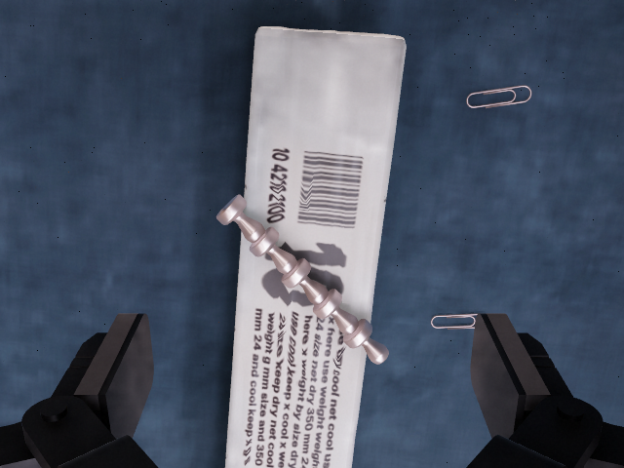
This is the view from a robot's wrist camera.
[request] Tell me how far into the scene point x=253, y=96 sits, measured from the camera. I need it in inches. Reply in plain English.
[reply] Point x=253, y=96 sits 8.6 in from the camera.
[request] Tell me how far into the scene the beaded rod located at x=360, y=329 sits, measured from the camera. I need it in inches. Reply in plain English.
[reply] The beaded rod located at x=360, y=329 sits 9.1 in from the camera.
[request] Tell me how far into the scene point x=356, y=339 sits, measured from the camera. I need it in inches. Reply in plain English.
[reply] Point x=356, y=339 sits 9.1 in from the camera.
[request] Tell me how far into the scene point x=323, y=106 sits, measured from the camera. I need it in inches. Reply in plain English.
[reply] Point x=323, y=106 sits 8.6 in from the camera.
